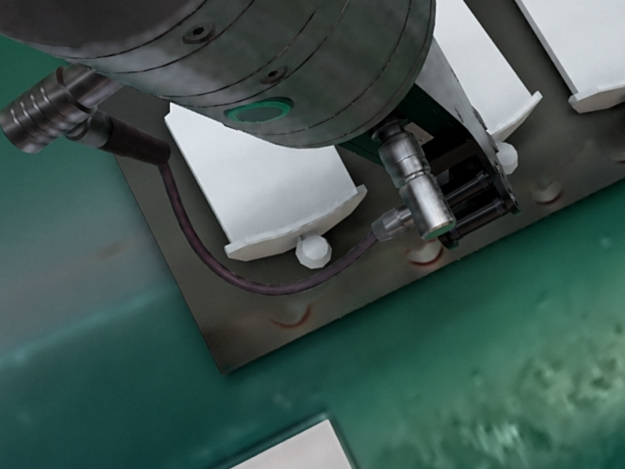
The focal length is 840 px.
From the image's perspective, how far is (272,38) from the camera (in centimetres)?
13.2

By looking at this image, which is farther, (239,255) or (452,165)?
(239,255)

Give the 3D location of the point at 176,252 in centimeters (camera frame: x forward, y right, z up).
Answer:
(32.4, -5.2, -0.7)

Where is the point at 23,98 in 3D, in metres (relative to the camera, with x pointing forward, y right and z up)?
(0.171, -0.057, 0.027)

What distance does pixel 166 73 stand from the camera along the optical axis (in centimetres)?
13.1

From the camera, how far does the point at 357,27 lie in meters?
0.148

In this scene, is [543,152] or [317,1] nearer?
[317,1]

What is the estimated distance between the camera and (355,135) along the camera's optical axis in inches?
7.19

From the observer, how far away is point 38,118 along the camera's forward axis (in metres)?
0.169

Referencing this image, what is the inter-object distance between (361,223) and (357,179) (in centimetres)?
1.8

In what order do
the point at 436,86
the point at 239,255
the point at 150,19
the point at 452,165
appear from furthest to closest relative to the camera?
the point at 239,255 → the point at 452,165 → the point at 436,86 → the point at 150,19

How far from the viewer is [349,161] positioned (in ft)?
1.130

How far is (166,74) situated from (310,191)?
19.5 centimetres

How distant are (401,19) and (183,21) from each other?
5.7cm

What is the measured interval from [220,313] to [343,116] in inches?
6.53

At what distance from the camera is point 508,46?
369mm

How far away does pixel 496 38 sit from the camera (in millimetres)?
369
